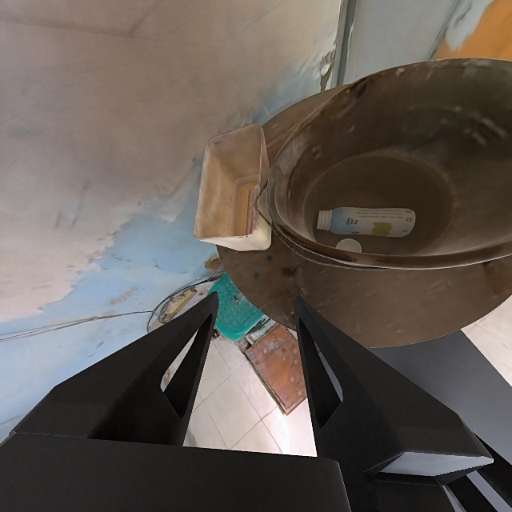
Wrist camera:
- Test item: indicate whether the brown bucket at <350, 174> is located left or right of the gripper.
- Right.
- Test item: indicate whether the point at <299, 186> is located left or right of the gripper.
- Right.
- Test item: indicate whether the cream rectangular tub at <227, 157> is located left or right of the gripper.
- Left.
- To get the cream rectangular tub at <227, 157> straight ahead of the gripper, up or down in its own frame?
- Up.
